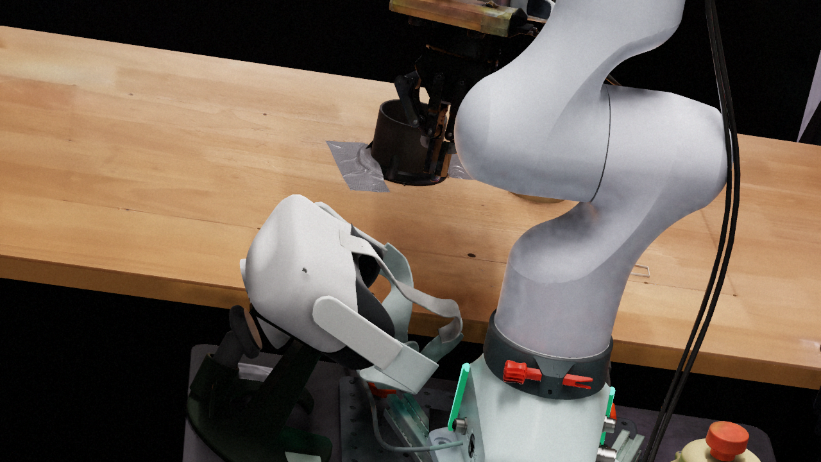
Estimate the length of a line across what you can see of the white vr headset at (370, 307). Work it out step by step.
Real size ~ 22.5 cm
Edge pixels: (255, 236), (445, 354)
Size in the image = sqrt((445 - 255)**2 + (354 - 236)**2) = 224 px
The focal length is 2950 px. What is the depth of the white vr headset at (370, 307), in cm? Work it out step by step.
Depth = focal length * real size / size in the image = 2950 * 22.5 / 224 = 296.3 cm
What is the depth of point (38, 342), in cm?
407.5
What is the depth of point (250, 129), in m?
3.436
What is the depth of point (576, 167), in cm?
263.0
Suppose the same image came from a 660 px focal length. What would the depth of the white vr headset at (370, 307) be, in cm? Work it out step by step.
Depth = focal length * real size / size in the image = 660 * 22.5 / 224 = 66.3 cm
